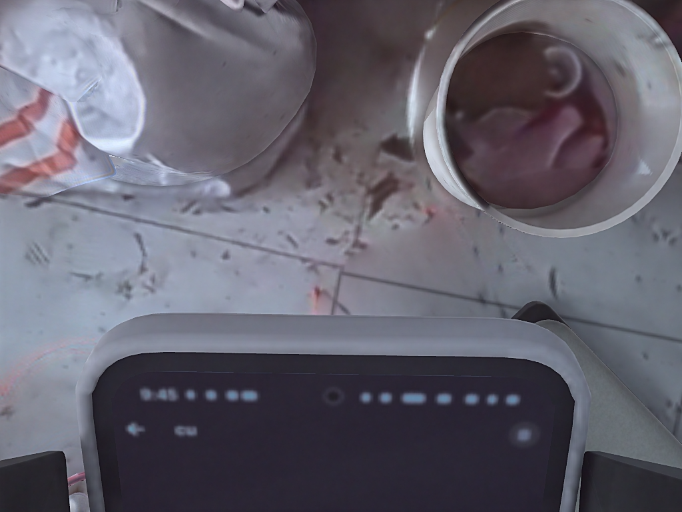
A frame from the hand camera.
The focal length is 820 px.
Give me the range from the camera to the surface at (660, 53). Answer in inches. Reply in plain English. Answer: I'd estimate 36.8in.
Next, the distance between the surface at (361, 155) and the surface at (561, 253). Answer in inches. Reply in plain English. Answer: Looks like 13.9in.
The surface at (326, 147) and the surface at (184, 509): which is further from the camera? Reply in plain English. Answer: Looks like the surface at (326, 147).
